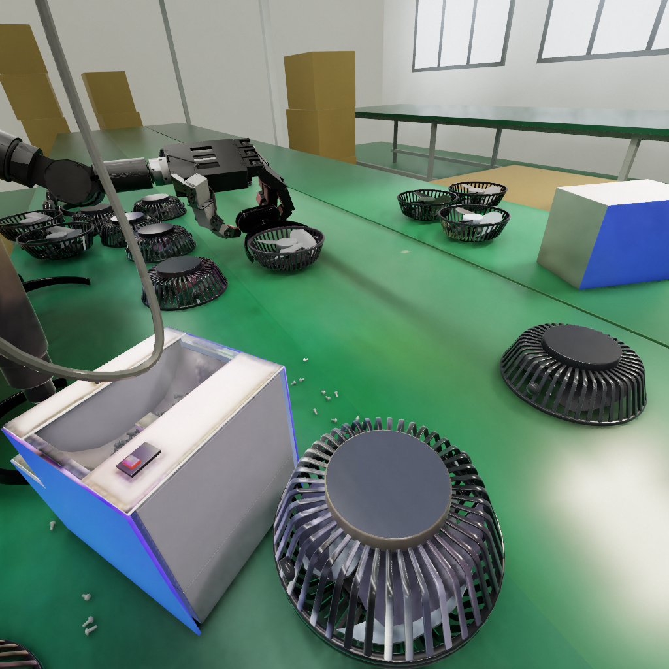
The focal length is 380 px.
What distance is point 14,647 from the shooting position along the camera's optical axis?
23.9cm

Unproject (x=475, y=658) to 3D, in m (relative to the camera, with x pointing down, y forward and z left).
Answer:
(0.197, 0.231, -0.086)

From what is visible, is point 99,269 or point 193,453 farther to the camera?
point 99,269

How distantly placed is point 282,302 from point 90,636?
0.45 meters

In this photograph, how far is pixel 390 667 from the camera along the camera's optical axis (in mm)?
190

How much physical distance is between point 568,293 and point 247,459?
57.5 centimetres

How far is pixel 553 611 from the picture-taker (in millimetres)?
249

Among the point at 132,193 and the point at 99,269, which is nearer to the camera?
the point at 99,269

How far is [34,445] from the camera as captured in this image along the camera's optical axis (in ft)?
0.68

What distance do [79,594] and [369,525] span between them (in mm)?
229

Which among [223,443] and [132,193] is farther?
[132,193]

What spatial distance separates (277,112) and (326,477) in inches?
93.67

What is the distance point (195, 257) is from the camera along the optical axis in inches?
26.07

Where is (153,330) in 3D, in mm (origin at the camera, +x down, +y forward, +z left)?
(-5, 563, 270)

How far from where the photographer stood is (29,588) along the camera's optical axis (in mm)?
275

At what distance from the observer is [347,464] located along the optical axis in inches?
9.08

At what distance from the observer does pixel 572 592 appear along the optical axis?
257 millimetres
